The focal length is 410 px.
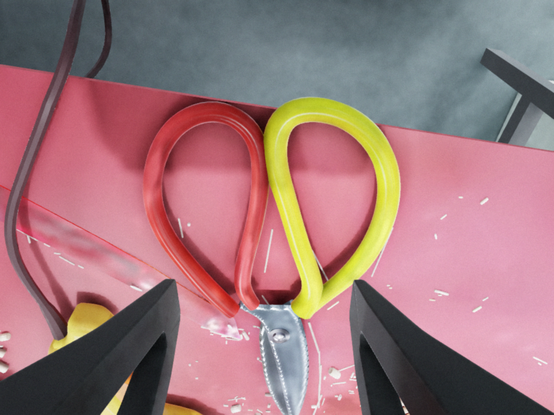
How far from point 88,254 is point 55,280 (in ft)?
0.099

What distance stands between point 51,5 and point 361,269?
2.872 ft

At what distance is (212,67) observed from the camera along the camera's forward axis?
0.854m

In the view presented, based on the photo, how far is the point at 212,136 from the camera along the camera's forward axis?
0.529 ft

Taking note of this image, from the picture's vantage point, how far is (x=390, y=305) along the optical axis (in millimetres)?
94

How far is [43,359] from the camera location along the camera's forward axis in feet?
0.228

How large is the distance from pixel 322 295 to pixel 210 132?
0.301ft

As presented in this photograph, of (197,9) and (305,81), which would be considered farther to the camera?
(305,81)

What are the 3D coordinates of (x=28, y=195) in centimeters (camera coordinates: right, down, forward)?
(-10.8, -0.5, 17.9)

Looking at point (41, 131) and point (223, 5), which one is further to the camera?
point (223, 5)

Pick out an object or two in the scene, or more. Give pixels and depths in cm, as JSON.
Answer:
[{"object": "dark glue gun cord", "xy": [60, 76], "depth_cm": 14.0}, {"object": "scissors", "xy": [267, 165], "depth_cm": 15.7}]

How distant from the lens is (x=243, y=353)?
24.3 cm

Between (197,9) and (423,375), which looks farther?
(197,9)

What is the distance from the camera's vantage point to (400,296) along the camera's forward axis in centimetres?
21.2

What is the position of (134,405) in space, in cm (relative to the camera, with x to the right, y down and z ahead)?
(-3.3, 4.6, 9.6)

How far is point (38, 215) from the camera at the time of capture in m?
0.185

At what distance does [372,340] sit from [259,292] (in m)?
0.125

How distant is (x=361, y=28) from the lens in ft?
2.640
